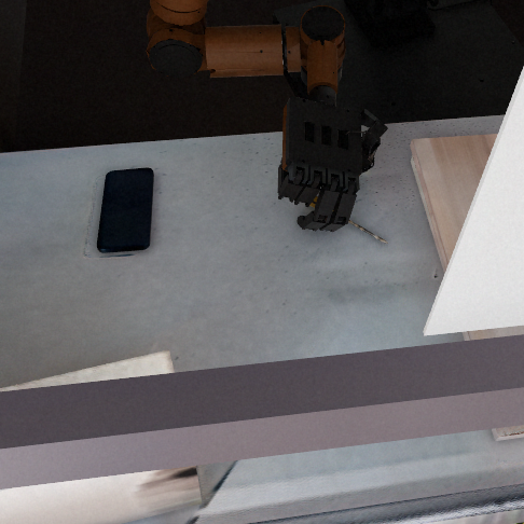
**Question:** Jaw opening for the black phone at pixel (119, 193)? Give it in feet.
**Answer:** 0.3 feet.

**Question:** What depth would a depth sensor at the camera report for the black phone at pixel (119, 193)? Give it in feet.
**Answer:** 4.1 feet.

